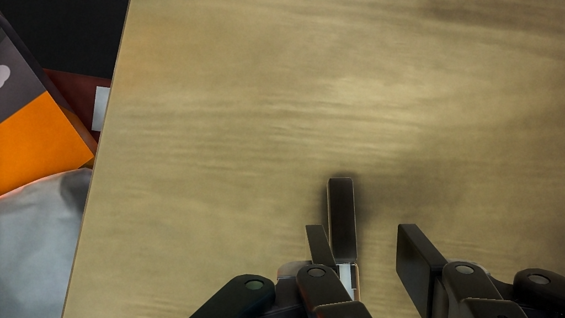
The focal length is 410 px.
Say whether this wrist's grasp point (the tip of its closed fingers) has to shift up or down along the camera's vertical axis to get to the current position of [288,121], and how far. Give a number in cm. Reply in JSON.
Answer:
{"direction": "up", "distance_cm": 5.6}

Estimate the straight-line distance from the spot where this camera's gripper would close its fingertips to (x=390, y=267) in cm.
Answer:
4.8

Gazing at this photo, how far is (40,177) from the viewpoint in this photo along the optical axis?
0.360 meters

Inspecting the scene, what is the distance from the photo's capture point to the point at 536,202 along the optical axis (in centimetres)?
21.0

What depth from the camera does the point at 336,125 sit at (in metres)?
0.220

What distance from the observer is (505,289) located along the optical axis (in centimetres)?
11.9

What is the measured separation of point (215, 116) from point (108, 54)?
94.7 centimetres

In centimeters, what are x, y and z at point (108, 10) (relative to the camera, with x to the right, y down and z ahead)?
(-45.4, -38.7, 106.9)

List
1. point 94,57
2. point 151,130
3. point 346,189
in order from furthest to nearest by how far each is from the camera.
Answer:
1. point 94,57
2. point 151,130
3. point 346,189

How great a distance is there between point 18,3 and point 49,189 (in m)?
0.989

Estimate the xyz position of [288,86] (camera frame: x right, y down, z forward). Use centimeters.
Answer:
(0.4, -4.0, 22.5)

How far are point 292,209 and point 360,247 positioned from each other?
3.9 centimetres

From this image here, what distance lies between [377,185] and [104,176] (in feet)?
0.473

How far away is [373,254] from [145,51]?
0.167 meters

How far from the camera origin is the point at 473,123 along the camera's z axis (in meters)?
0.219

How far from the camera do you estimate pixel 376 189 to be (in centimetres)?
21.3

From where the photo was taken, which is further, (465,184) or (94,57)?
(94,57)

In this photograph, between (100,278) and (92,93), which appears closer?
(100,278)

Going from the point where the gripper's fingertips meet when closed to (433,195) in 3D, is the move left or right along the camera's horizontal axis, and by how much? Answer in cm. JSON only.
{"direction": "right", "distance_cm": 4.7}

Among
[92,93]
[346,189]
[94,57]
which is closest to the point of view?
[346,189]

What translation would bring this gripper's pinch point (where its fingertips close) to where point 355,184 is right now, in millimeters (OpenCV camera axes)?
(7, -22, 47)

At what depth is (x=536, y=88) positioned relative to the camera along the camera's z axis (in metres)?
0.223

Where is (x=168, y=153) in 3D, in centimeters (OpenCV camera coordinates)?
(-6.1, -0.3, 21.9)

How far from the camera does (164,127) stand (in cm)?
22.2

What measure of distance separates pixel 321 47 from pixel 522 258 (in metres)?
0.151

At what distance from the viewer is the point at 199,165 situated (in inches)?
8.55

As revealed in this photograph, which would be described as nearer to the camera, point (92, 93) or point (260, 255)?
point (260, 255)
